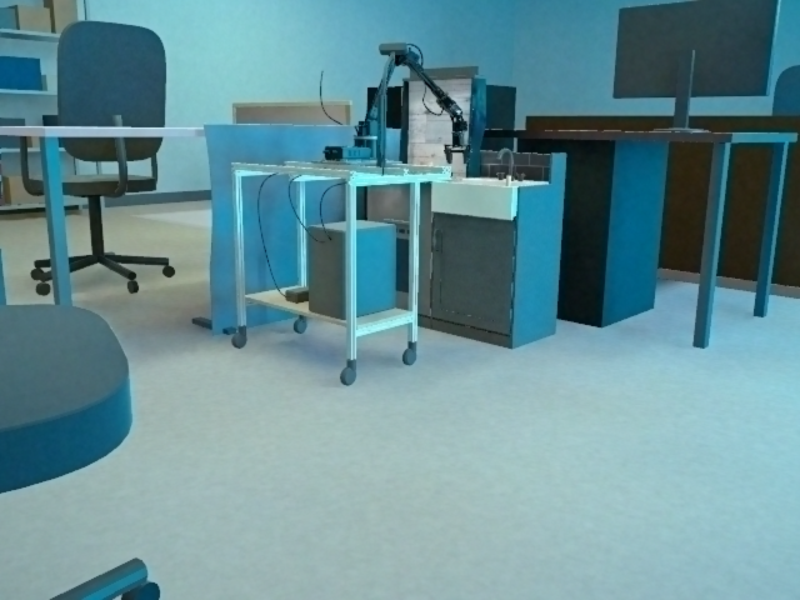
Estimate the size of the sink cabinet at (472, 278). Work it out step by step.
True span ≈ 37.7 cm
Endpoints: (470, 324), (475, 216)
Span in the image = sqrt((475 - 470)^2 + (324 - 216)^2) = 108 px
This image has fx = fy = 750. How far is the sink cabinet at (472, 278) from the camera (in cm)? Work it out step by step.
Distance = focal length * true span / span in the image = 750 * 37.7 / 108 = 261.8 cm
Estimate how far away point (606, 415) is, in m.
1.94
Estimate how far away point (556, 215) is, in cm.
257.9
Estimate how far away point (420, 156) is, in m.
2.94
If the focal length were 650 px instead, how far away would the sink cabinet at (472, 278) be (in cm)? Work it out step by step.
Distance = focal length * true span / span in the image = 650 * 37.7 / 108 = 226.9 cm
